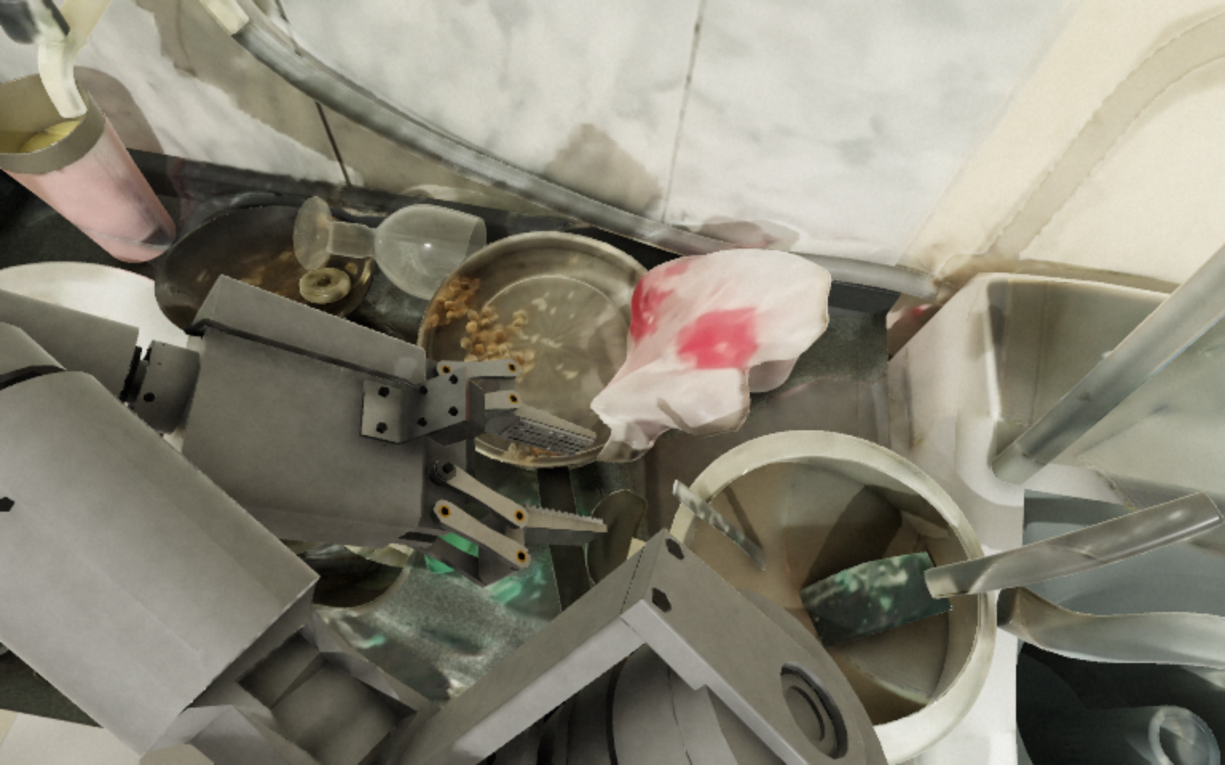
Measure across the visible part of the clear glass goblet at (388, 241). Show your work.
True size ≈ 16.2 cm
Endpoints: (296, 218), (462, 260)
Size in the image = √((462 - 296)² + (260 - 218)²) = 171 px
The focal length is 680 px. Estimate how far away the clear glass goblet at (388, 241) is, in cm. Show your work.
Depth = focal length · true size / size in the image = 680 · 16.2 / 171 = 64.4 cm
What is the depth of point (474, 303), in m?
0.607
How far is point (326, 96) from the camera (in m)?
0.545
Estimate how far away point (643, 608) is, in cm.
13.1
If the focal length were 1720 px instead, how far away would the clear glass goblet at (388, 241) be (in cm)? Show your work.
Depth = focal length · true size / size in the image = 1720 · 16.2 / 171 = 162.9 cm
